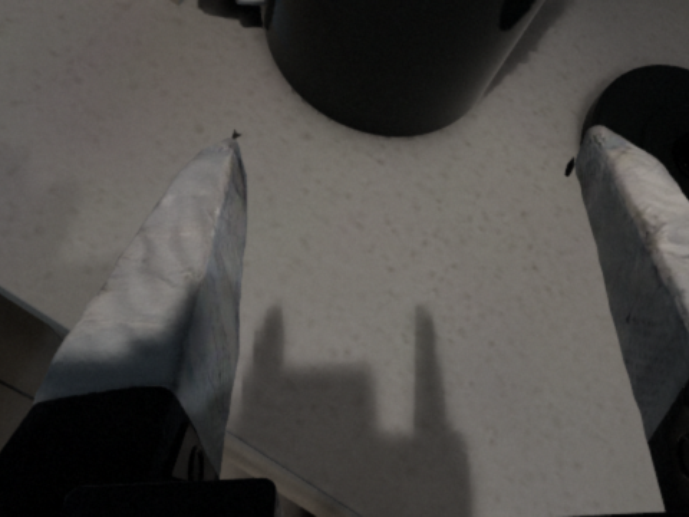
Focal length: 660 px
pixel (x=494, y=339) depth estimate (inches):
13.8
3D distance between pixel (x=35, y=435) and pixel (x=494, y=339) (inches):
11.9
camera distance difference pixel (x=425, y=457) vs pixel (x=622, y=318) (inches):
8.9
